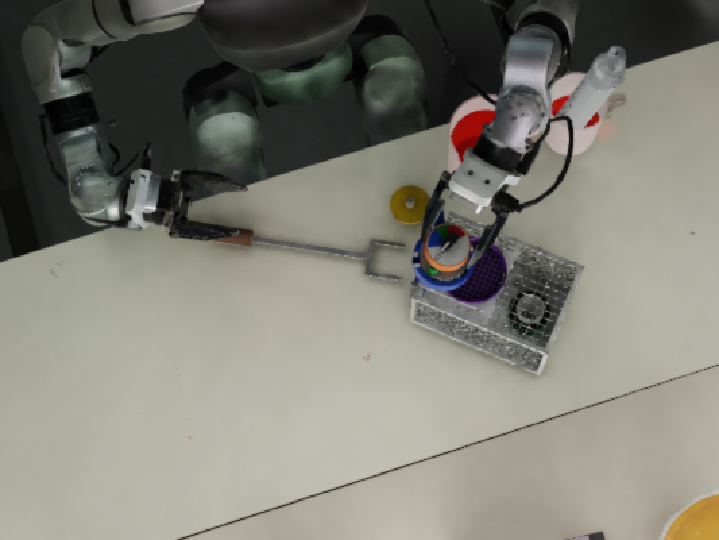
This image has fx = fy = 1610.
distance from the clear syringe at pixel <596, 81> to the cage at pixel <445, 313> (feet): 1.1
camera range to the round orange dial at pixel <455, 250> (feet): 5.8
lens-to-fork at pixel <248, 235> distance (feet): 6.5
the cage at pixel <445, 313> depth estimate (feet): 6.4
the fork at pixel <248, 235> ↔ the round yellow lid at pixel <406, 209> distance (feet): 0.6
distance from camera to the clear syringe at pixel <596, 81> (feet): 6.2
